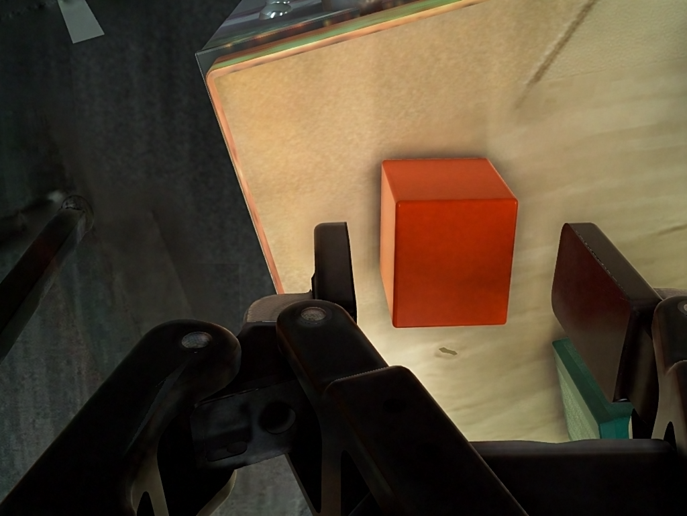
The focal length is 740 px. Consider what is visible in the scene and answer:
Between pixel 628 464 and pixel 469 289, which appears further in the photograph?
pixel 469 289

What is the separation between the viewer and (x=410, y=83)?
18.5 centimetres

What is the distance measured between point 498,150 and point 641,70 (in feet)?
0.130

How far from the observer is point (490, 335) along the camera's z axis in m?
0.217

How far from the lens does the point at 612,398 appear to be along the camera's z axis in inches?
5.37

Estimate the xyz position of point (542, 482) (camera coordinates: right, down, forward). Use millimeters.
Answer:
(23, 26, 88)

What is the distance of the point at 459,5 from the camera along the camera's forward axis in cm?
17.8

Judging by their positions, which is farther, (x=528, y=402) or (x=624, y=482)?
(x=528, y=402)

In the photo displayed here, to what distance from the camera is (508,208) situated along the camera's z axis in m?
0.165

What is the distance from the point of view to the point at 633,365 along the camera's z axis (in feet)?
0.432

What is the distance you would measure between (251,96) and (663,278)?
0.412 ft

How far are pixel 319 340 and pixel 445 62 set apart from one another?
99mm

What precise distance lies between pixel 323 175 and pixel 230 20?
0.285 feet

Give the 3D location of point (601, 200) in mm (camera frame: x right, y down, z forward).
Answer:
(70, -15, 200)

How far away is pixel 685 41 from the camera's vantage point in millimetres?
184

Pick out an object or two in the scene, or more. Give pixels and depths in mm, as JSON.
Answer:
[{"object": "red block", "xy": [430, 269], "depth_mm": 170}]

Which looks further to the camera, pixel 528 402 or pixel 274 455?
pixel 528 402

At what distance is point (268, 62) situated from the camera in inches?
7.15
